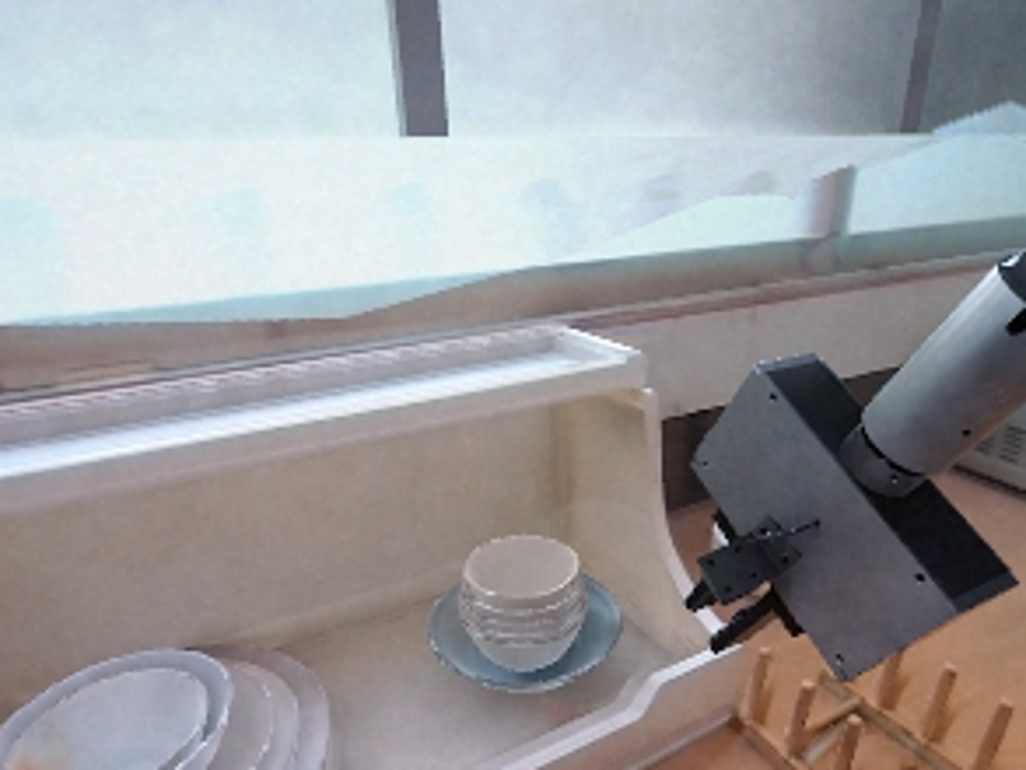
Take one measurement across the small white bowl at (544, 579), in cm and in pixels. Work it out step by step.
Physical size: about 9.7 cm
Opposite edges: (463, 574), (576, 574)
Size in pixels = 576 - 463 = 113 px
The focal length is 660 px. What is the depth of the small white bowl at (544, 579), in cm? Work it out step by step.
Distance from the camera = focal length * physical size / size in pixels = 660 * 9.7 / 113 = 56.7 cm
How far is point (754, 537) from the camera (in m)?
0.355
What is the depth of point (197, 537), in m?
0.553
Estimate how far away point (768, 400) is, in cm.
33.0
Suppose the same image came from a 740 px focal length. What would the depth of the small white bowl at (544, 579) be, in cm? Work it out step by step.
Distance from the camera = focal length * physical size / size in pixels = 740 * 9.7 / 113 = 63.5 cm
